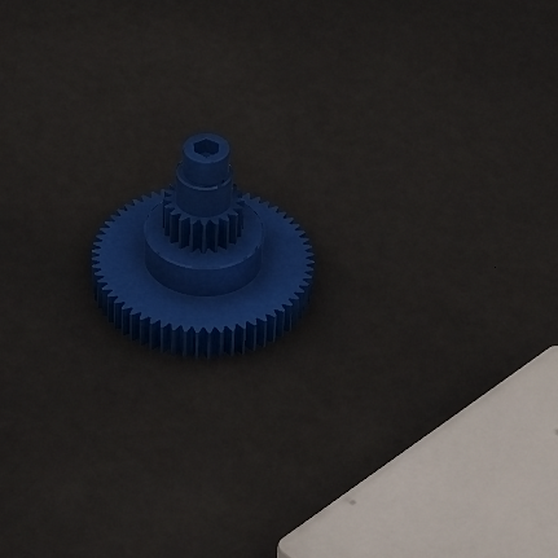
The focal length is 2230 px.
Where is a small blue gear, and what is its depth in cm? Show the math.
Pixel: (216, 225)
Edge pixels: (163, 204), (243, 211)
Size in the image = √((243 - 163)² + (211 - 204)²) = 80 px
Actual size ≈ 2.2 cm
Depth = focal length · actual size / size in the image = 2230 · 2.2 / 80 = 61.3 cm
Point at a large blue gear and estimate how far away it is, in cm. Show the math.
Pixel: (209, 310)
Edge pixels: (92, 269), (313, 279)
Size in the image = √((313 - 92)² + (279 - 269)²) = 221 px
Actual size ≈ 6.2 cm
Depth = focal length · actual size / size in the image = 2230 · 6.2 / 221 = 62.6 cm
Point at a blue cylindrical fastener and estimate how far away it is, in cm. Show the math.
Pixel: (196, 165)
Edge pixels: (206, 133), (206, 185)
Size in the image = 185 - 133 = 52 px
Actual size ≈ 1.5 cm
Depth = focal length · actual size / size in the image = 2230 · 1.5 / 52 = 64.3 cm
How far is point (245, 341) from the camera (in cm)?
61.4
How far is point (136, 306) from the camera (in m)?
0.61
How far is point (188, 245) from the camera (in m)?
0.61
